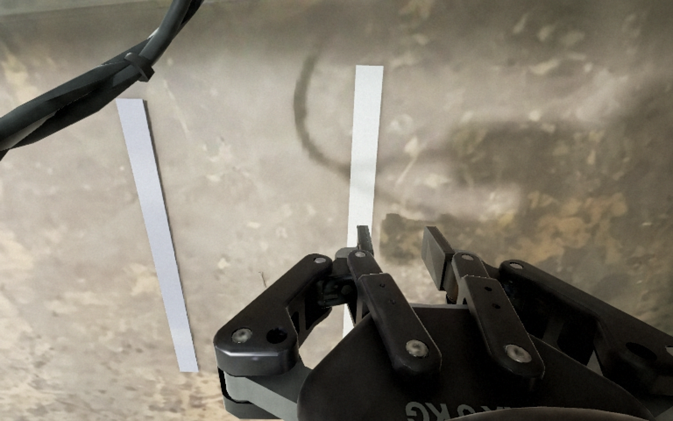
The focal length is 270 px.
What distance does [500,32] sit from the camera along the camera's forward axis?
0.562 feet

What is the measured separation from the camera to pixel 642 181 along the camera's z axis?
0.651ft

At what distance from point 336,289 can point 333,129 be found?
4.81 inches

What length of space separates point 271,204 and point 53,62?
179mm

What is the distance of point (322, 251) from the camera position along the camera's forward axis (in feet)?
0.749

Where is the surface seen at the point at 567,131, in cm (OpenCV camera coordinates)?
(16.3, -5.6, 18.9)

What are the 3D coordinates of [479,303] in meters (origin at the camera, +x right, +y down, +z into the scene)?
(0.046, 0.029, 0.085)

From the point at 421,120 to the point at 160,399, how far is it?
39.0 centimetres

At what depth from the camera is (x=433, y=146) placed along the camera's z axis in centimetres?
19.6

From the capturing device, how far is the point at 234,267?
0.777ft

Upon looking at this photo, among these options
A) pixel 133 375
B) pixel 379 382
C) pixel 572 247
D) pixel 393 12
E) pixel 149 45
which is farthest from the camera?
pixel 133 375

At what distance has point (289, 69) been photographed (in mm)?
184

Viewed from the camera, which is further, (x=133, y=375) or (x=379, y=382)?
(x=133, y=375)

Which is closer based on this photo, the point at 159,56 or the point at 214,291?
the point at 159,56

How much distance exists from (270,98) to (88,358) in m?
0.328

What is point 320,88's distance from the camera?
186 millimetres

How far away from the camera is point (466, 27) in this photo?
171 mm

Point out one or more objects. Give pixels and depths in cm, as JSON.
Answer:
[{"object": "long white strip", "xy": [371, 80], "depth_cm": 18.1}]
